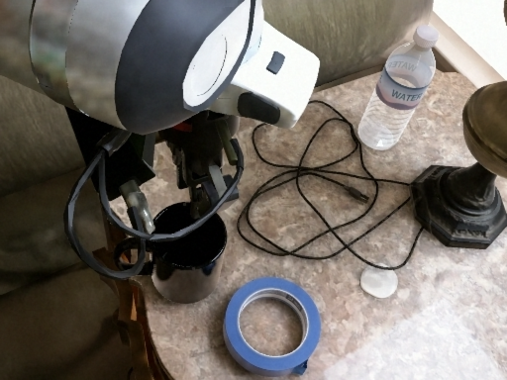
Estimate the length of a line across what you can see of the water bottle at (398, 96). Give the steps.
Physical size ≈ 6.0 cm
Edge pixels: (376, 85), (416, 105)
Size in pixels = √((416 − 376)² + (105 − 85)²) = 45 px
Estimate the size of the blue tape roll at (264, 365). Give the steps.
Physical size ≈ 11.0 cm
Edge pixels: (256, 374), (287, 280)
Size in pixels = √((287 − 256)² + (374 − 280)²) = 99 px
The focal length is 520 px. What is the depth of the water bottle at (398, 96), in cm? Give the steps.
Distance from the camera = focal length × physical size ÷ size in pixels = 520 × 6.0 ÷ 45 = 69.3 cm
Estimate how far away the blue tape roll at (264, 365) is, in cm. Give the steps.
Distance from the camera = focal length × physical size ÷ size in pixels = 520 × 11.0 ÷ 99 = 57.8 cm
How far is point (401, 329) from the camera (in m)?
0.624
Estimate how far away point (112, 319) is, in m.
1.117
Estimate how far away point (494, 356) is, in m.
0.619
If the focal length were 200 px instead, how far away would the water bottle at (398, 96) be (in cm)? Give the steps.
Distance from the camera = focal length × physical size ÷ size in pixels = 200 × 6.0 ÷ 45 = 26.7 cm
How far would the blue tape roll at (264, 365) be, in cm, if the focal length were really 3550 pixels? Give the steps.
Distance from the camera = focal length × physical size ÷ size in pixels = 3550 × 11.0 ÷ 99 = 394.4 cm
